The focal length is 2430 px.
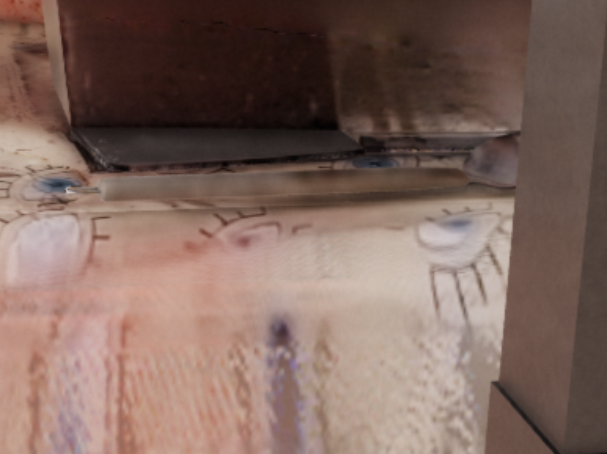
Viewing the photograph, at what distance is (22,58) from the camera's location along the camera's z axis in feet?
5.506

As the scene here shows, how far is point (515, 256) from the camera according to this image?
994mm

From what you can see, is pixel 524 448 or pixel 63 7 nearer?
pixel 524 448

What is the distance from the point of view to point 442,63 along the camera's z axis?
154.6 cm

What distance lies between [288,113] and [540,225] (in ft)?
1.954

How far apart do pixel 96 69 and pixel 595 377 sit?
0.639 metres

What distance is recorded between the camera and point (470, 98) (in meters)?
1.561

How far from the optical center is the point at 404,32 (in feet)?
5.024

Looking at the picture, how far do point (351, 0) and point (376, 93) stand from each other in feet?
0.220

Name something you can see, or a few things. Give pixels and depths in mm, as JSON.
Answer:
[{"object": "hand trowel", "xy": [483, 168], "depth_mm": 1498}, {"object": "black tray", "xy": [241, 145], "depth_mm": 1517}]

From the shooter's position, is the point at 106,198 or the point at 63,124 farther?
the point at 63,124

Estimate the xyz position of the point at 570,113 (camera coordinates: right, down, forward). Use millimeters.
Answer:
(102, -43, 931)

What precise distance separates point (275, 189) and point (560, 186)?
484 mm

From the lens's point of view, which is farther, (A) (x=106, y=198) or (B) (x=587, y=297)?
(A) (x=106, y=198)

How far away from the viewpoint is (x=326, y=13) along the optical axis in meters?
1.518

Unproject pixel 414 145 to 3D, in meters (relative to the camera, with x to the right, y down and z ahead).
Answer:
(0.069, -0.051, 1.525)

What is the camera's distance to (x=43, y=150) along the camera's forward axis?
1.503 metres

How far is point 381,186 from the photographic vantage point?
56.87 inches
